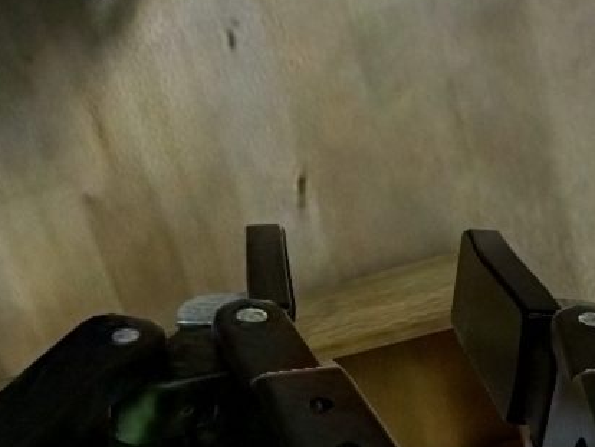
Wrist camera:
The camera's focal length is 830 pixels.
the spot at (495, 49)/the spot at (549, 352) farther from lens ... spot at (495, 49)
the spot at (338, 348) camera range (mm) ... 323
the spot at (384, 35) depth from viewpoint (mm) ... 334
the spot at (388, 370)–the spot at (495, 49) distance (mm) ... 144
